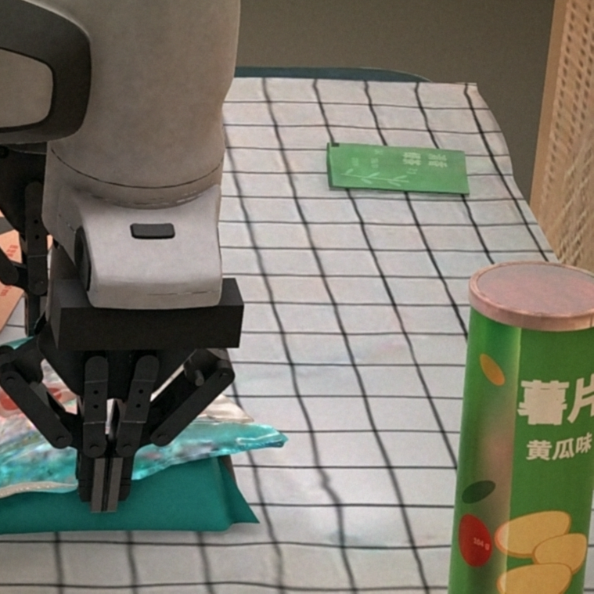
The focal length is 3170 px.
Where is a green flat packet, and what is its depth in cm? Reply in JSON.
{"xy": [409, 161], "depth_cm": 224.9}
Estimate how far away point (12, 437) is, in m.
1.71
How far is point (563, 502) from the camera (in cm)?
153.2
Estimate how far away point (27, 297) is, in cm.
185.3
